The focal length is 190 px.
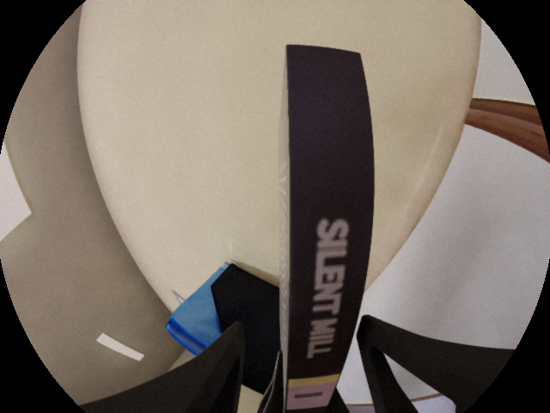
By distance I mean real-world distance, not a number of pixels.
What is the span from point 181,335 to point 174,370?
1.350 ft

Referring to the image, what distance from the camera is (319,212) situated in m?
0.055

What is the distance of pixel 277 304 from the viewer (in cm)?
43.0

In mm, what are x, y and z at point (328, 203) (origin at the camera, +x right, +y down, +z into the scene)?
(16, -1, 54)

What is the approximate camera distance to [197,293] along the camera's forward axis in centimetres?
40.6

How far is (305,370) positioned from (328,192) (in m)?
0.077

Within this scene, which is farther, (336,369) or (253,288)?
(253,288)

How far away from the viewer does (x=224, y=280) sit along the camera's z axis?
457 millimetres

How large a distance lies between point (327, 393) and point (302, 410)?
26 mm

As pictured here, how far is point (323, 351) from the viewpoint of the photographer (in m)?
0.062

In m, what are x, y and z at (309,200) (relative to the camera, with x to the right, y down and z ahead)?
(0.010, -0.002, 0.054)

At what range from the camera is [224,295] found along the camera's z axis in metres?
0.419

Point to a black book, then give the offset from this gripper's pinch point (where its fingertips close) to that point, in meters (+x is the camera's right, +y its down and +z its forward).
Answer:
(338, 249), offset (0.007, -0.041, -0.014)

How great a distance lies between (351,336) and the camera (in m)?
0.061

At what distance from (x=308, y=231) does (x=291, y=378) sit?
0.072 meters

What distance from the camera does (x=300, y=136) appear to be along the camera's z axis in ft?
0.171

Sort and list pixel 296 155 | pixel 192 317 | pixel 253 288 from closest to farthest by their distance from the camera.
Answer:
pixel 296 155, pixel 192 317, pixel 253 288

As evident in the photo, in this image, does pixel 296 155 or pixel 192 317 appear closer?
pixel 296 155
